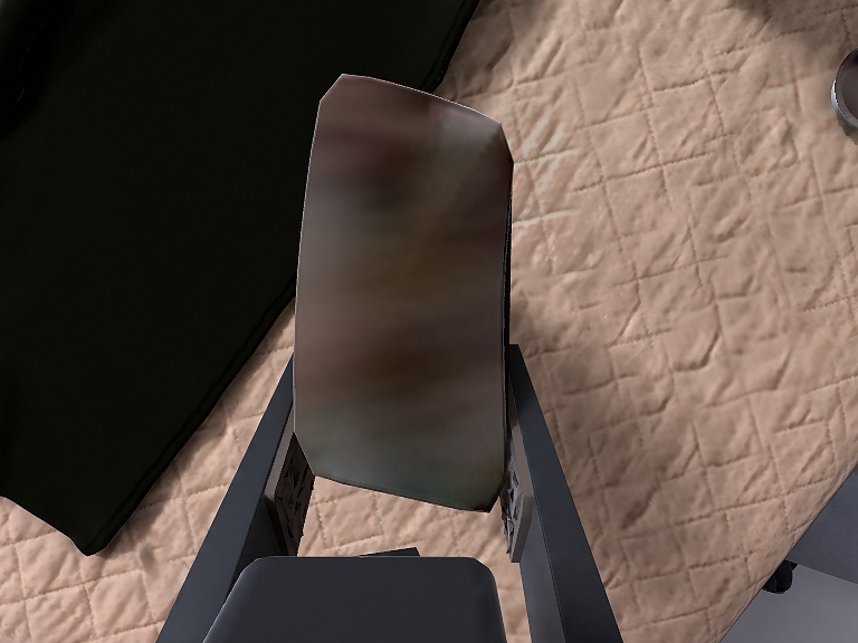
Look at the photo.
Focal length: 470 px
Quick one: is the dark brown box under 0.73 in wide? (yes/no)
No.

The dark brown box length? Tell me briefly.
End to end, the dark brown box spans about 3.5 in.

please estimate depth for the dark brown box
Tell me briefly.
Along the camera's viewing axis, the dark brown box is 3.9 in out.

